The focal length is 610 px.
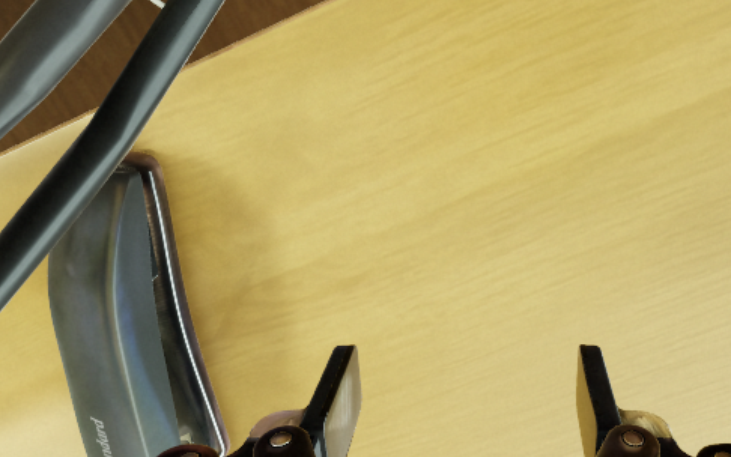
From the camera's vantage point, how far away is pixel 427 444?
1.127ft

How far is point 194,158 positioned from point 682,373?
26.7 cm

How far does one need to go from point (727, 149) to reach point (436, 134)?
0.442 feet

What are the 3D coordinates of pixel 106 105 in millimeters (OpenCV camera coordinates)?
(-29, -15, 78)

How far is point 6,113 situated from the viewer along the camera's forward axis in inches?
2.76

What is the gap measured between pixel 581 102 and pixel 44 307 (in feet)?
0.946

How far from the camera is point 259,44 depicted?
28.0cm

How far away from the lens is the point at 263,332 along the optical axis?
0.336m

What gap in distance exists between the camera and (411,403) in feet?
1.100

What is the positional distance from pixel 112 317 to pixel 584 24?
0.766ft

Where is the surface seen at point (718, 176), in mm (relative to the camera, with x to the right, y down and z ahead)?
(165, -24, 254)

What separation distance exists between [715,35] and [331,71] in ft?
0.557

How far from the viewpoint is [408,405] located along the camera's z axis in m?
0.336

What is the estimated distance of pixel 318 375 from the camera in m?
0.340

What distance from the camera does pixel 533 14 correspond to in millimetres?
248

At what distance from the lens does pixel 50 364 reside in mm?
369

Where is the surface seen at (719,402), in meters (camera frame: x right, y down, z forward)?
(0.191, 0.094, 0.297)

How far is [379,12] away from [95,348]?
0.603 ft
